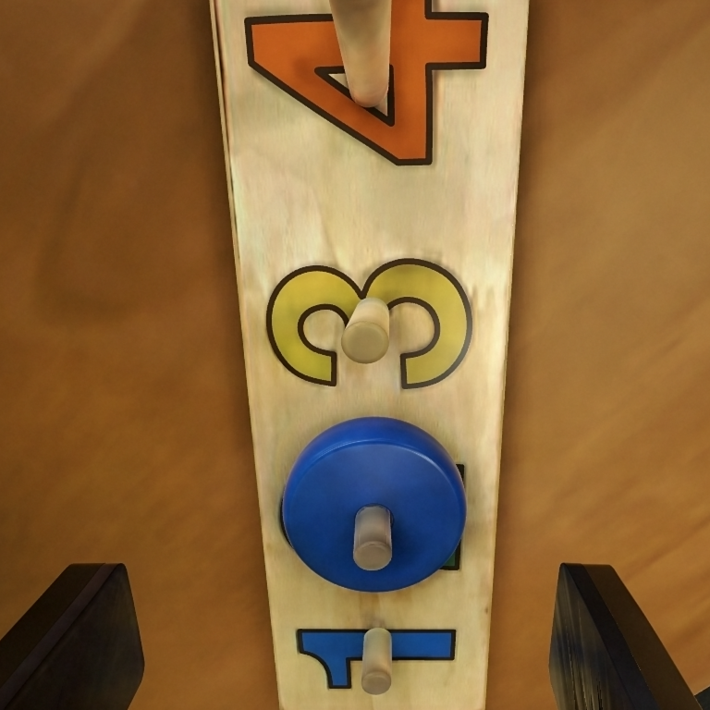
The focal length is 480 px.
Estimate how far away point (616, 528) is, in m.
0.12
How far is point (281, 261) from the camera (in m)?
0.09
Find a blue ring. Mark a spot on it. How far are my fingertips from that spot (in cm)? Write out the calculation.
Where the fingertips would meet: pixel (348, 589), depth ≈ 7.6 cm
Blue ring: pixel (322, 494), depth ≈ 9.6 cm
Forward = object depth − fingertip depth = 9.6 − 7.6 = 2.0 cm
Right of the fingertips ≈ -0.7 cm
Down from the fingertips ≈ -0.9 cm
Straight-line distance = √(forward² + right² + down²) = √(2.0² + (-0.7)² + (-0.9)²) = 2.3 cm
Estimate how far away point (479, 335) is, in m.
0.10
